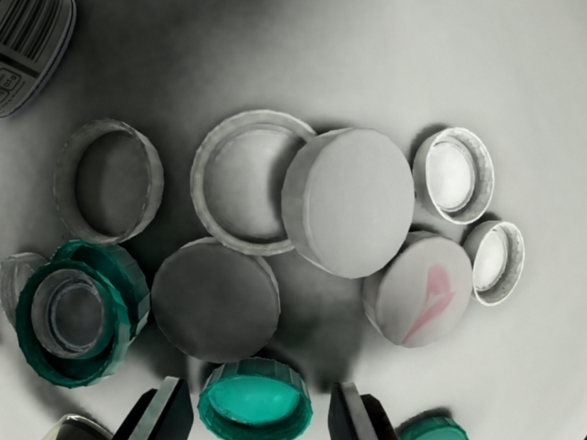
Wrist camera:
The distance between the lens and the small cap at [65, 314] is 6.3 cm.
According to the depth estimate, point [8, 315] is 6.8 cm from the camera.
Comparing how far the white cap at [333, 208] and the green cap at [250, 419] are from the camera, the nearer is the white cap.
